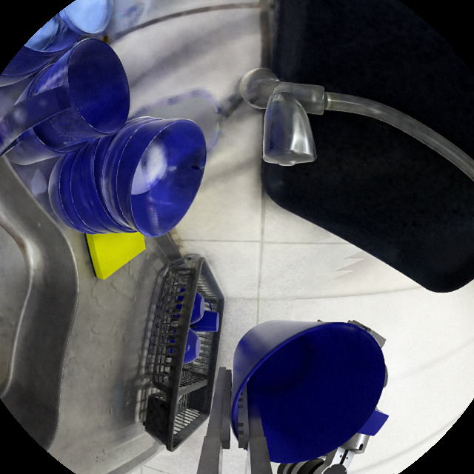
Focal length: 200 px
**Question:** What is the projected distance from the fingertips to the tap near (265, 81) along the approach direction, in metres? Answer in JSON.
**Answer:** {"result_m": 0.083}

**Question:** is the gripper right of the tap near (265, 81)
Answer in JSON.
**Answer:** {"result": false}

